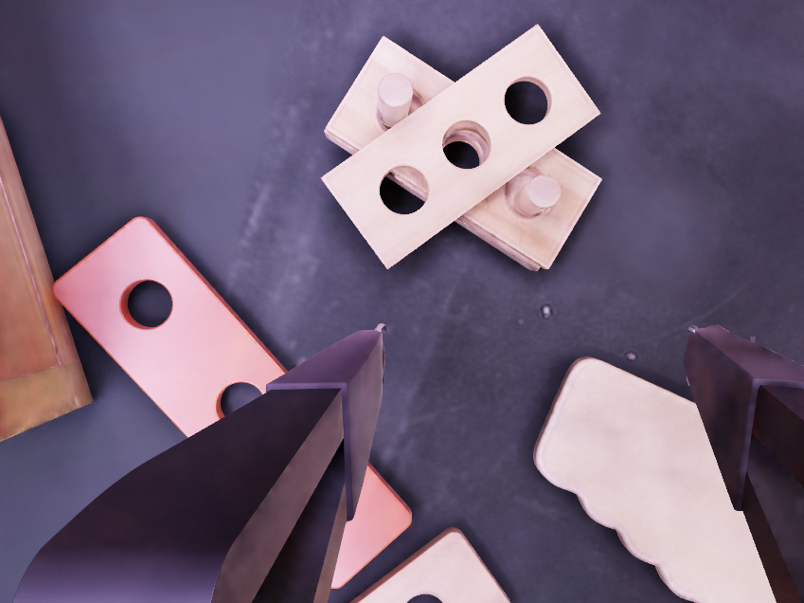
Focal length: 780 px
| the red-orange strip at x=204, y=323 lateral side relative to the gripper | left |
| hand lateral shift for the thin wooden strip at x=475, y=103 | left: 12 millimetres |
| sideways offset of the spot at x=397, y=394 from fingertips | left: 34 millimetres |
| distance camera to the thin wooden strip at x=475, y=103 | 201 millimetres |
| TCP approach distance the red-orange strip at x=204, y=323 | 42 millimetres |
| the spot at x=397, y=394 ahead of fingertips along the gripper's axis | 40 millimetres |
